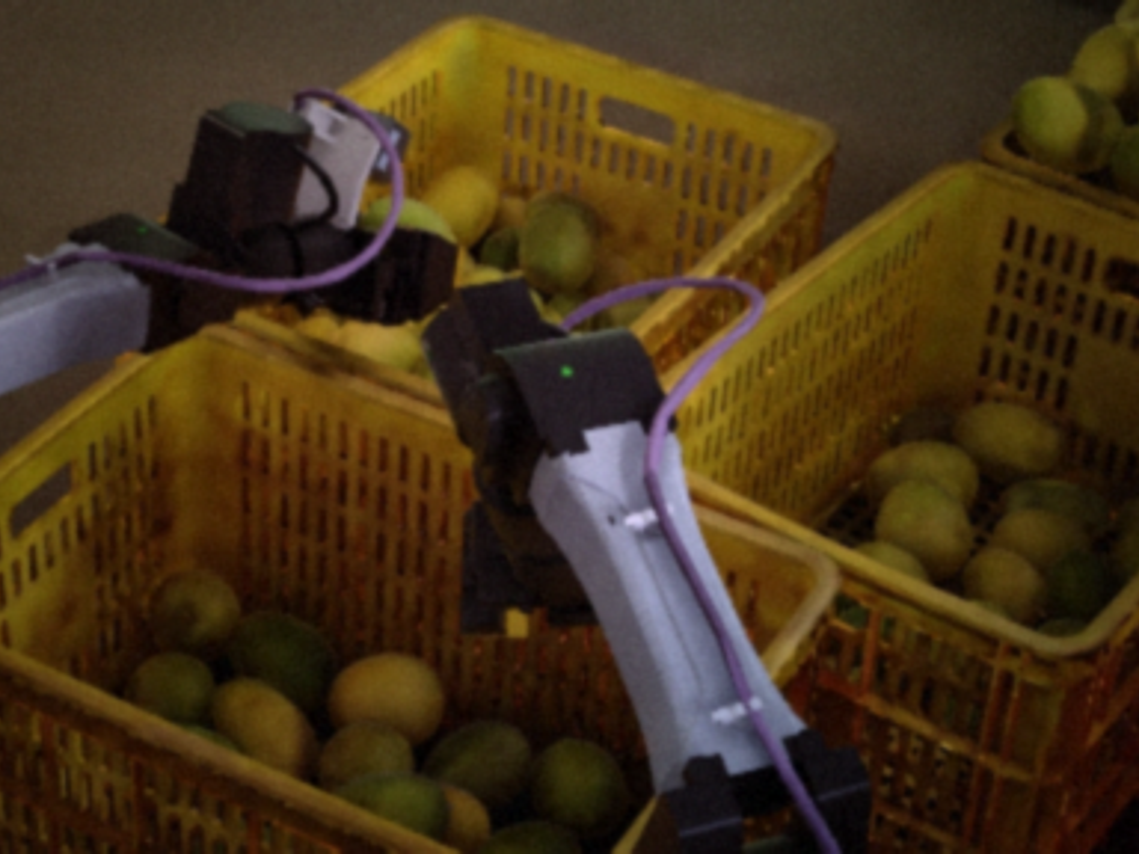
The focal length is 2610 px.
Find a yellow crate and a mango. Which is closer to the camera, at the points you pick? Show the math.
Yellow crate: pixel (431, 99), depth ≈ 213.0 cm
Mango: pixel (588, 781), depth ≈ 169.1 cm
Comparison: 169.1 < 213.0
Closer to the camera: mango
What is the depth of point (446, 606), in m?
1.75
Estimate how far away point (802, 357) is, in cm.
186.7
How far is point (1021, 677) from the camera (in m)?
1.53
